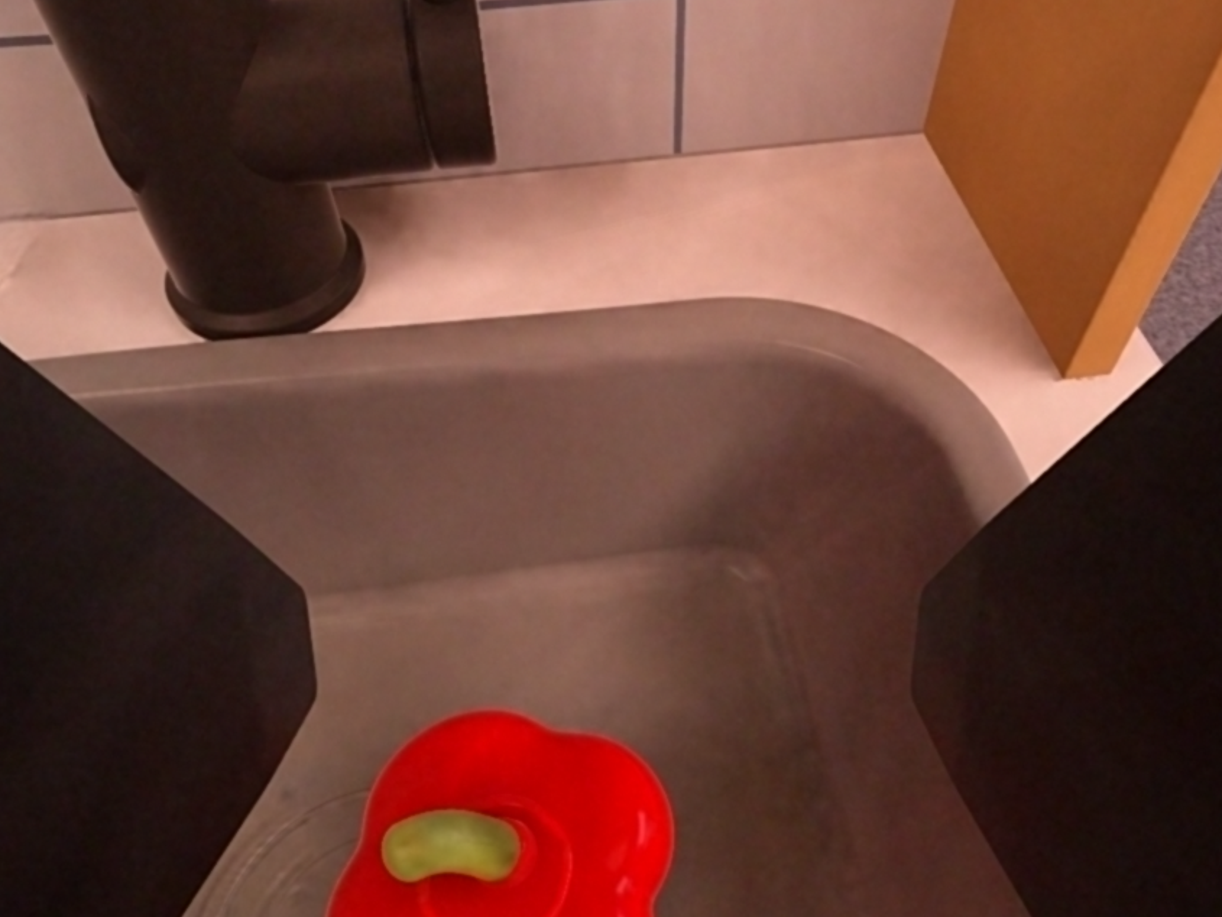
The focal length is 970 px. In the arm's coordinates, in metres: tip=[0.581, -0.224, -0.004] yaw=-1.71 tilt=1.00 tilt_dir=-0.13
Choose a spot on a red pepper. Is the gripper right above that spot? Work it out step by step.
Red pepper: at (537, 897)
Spot straight below the gripper: (624, 813)
Offset right in the picture ≈ -0.010 m
Offset up in the picture ≈ -0.012 m
Picture right, in the arm's axes = (cos(yaw), sin(yaw)) = (cos(-1.71), sin(-1.71)) = (-0.139, -0.990)
Picture up, in the arm's axes = (-sin(yaw), cos(yaw)) = (0.990, -0.139)
Move = offset right * picture right + offset up * picture up = -0.010 * (-0.139, -0.990) + (-0.012) * (0.990, -0.139) = (-0.010, 0.012) m
Target = tip + move = (0.581, -0.224) + (-0.010, 0.012) = (0.571, -0.212) m
Distance to move = sqrt((-0.010)^2 + 0.012^2) = 0.016 m
Lined up (within 0.02 m)? 0.016 < 0.02, so yes
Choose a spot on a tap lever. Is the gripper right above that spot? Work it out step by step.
Tap lever: at (457, 70)
Spot straight below the gripper: (624, 813)
Offset right in the picture ≈ -0.024 m
Offset up in the picture ≈ 0.095 m
Picture right, in the arm's axes = (cos(yaw), sin(yaw)) = (cos(-1.71), sin(-1.71)) = (-0.139, -0.990)
Picture up, in the arm's axes = (-sin(yaw), cos(yaw)) = (0.990, -0.139)
Move = offset right * picture right + offset up * picture up = -0.024 * (-0.139, -0.990) + 0.095 * (0.990, -0.139) = (0.097, 0.011) m
Target = tip + move = (0.581, -0.224) + (0.097, 0.011) = (0.678, -0.213) m
Distance to move = sqrt(0.097^2 + 0.011^2) = 0.098 m
Lined up (within 0.02 m)? 0.098 >= 0.02, so no
